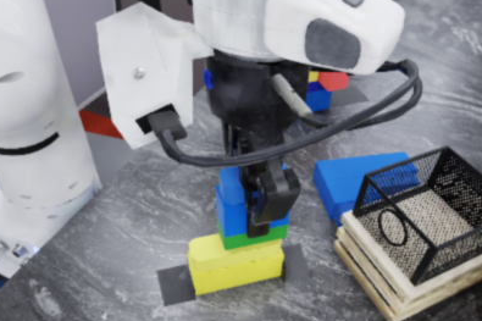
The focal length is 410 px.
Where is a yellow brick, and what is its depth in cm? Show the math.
Pixel: (266, 260)
Opposite edges: (189, 270), (282, 251)
Size in the image = sqrt((282 - 189)^2 + (270 - 251)^2) = 95 px
Physical size: about 9.8 cm
Depth = focal length * physical size / size in the image = 410 * 9.8 / 95 = 42.3 cm
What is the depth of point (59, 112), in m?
0.396
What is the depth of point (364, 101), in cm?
69.5
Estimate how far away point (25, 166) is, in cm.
43.1
